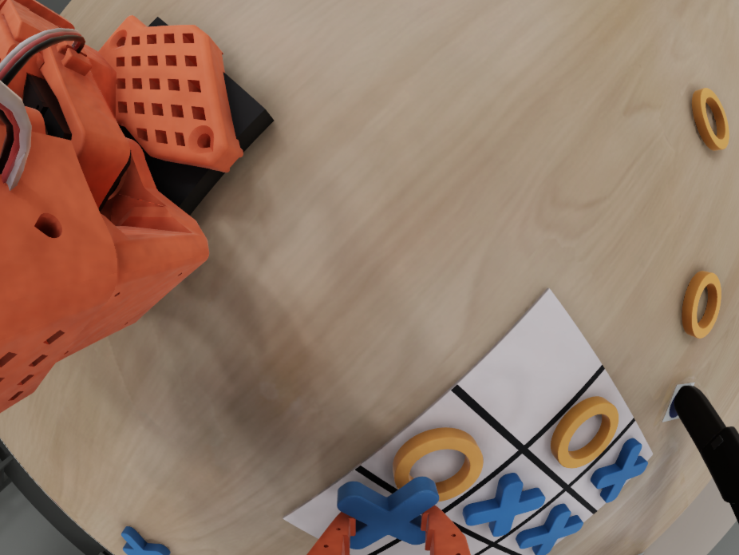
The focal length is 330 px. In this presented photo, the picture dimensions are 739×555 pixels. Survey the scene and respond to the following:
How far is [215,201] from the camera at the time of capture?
0.120 meters

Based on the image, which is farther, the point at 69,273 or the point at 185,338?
the point at 185,338

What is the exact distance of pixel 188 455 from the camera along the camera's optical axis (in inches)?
5.40

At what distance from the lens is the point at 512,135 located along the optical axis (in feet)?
0.395

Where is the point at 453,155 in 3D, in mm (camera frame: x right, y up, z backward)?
(33, 48, -121)

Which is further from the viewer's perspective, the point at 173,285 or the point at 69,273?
the point at 173,285

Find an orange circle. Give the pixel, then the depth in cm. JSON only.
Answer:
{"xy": [687, 314], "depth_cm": 13.2}

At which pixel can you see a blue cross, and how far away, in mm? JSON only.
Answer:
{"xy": [377, 517], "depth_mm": 105}

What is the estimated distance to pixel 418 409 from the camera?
0.137 metres

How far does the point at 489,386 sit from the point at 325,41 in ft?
0.533

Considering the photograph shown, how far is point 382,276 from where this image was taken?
0.417 feet

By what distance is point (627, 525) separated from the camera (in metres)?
0.169

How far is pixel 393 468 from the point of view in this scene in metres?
0.133

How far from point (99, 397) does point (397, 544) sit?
18.7 cm

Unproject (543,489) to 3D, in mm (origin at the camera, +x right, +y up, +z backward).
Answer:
(101, -123, -147)

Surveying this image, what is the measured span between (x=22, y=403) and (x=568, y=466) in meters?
0.354

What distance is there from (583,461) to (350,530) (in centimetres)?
12.8

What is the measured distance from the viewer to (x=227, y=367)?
0.428ft

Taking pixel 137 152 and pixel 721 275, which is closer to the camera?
pixel 137 152
